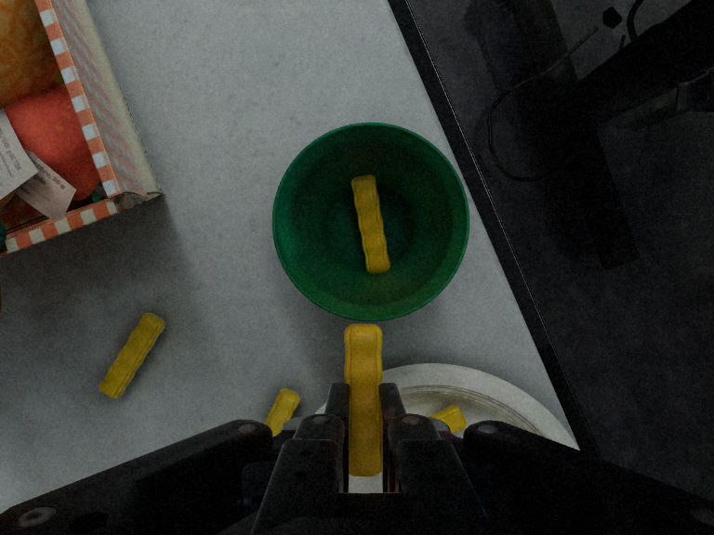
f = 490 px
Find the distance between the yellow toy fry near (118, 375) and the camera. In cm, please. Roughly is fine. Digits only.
27

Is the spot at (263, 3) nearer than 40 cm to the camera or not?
Yes.

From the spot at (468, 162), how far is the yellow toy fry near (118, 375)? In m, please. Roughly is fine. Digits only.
0.26

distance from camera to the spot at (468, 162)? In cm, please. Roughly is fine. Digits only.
34

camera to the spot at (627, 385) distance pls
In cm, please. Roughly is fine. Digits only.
115

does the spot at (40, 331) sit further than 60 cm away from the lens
No.

